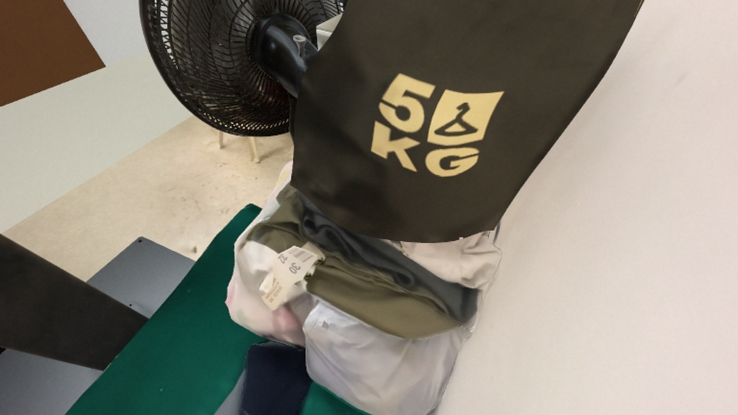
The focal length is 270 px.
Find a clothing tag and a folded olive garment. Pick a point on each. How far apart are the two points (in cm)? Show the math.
Clothing tag: at (293, 270), depth ≈ 33.0 cm
Folded olive garment: at (351, 296), depth ≈ 32.7 cm
Gap in the image plane ≈ 7.8 cm
Depth gap = 33.0 - 32.7 = 0.3 cm
Distance = sqrt(gap in the image plane^2 + depth gap^2) = sqrt(7.8^2 + 0.3^2) = 7.8 cm
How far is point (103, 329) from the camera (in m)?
0.634
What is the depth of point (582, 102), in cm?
22.8
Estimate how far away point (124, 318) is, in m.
0.677
